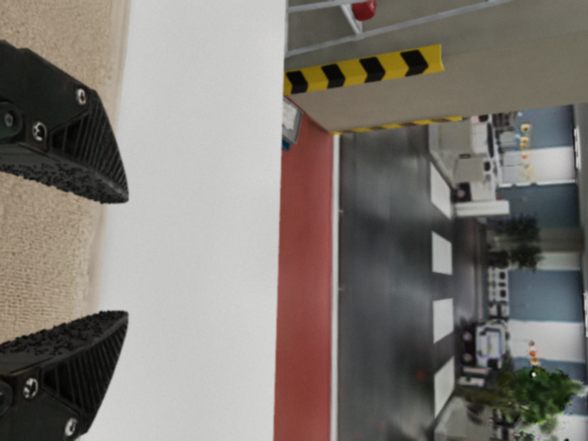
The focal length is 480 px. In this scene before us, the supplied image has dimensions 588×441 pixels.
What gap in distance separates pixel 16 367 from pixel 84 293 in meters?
0.219

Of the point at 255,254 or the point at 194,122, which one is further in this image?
the point at 255,254

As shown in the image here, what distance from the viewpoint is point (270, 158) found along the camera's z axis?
591 millimetres

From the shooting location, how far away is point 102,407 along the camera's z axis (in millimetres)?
349

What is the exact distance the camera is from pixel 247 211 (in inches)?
21.19

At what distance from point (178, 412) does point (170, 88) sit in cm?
28.5

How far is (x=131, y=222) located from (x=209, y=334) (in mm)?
147

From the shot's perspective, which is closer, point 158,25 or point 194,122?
point 158,25

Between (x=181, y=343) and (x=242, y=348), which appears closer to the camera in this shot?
(x=181, y=343)

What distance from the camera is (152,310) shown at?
398 millimetres

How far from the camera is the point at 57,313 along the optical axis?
12.12 inches

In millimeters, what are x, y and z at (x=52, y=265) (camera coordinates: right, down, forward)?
(-154, 28, 308)

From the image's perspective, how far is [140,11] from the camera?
1.305 ft

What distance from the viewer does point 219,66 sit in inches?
19.61

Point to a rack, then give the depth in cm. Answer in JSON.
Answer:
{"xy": [346, 9], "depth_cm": 195.1}

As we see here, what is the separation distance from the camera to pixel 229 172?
0.508 m

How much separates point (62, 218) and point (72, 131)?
0.632 feet

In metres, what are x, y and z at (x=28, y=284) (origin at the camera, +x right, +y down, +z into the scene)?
(-0.161, 0.039, 0.292)
